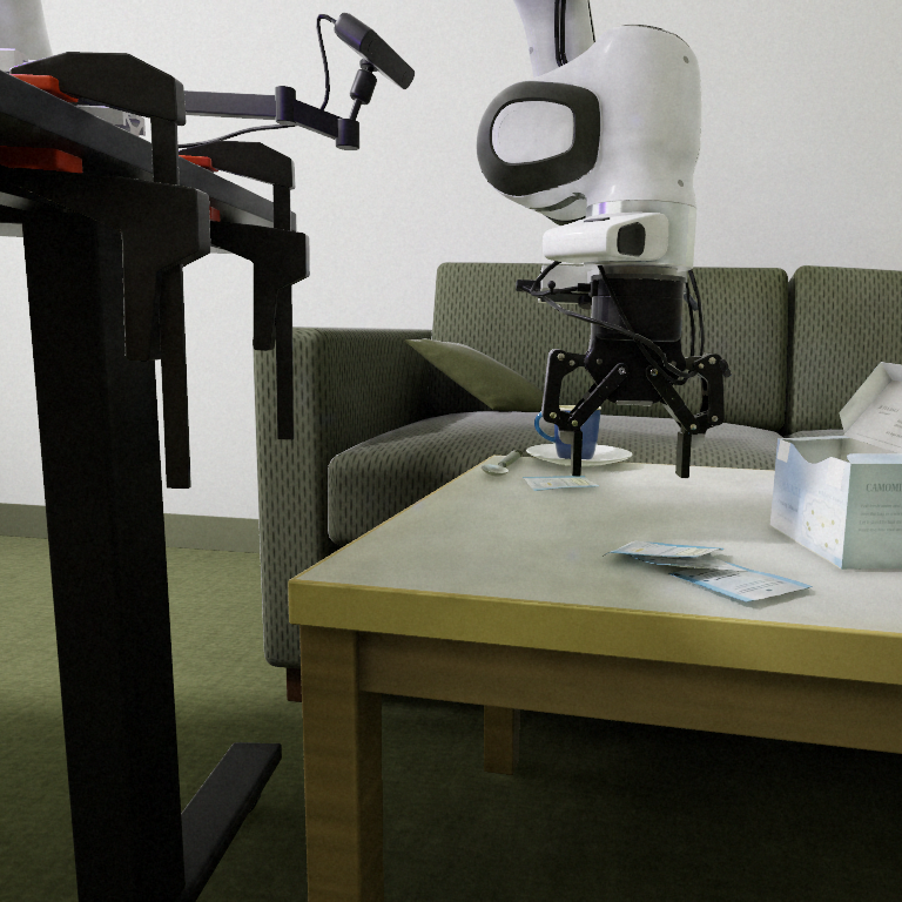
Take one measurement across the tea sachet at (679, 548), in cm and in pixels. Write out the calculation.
Actual span ~ 8.3 cm
Opposite edges: (619, 548), (721, 548)
Apparent span = 721 - 619 = 102 px
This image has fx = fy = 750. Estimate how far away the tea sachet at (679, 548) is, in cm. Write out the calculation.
Depth = focal length * actual span / apparent span = 750 * 8.3 / 102 = 61.0 cm
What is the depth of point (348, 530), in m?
1.180
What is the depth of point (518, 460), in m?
1.016
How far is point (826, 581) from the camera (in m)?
0.542
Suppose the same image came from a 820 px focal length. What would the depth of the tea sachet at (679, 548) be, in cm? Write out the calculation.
Depth = focal length * actual span / apparent span = 820 * 8.3 / 102 = 66.7 cm
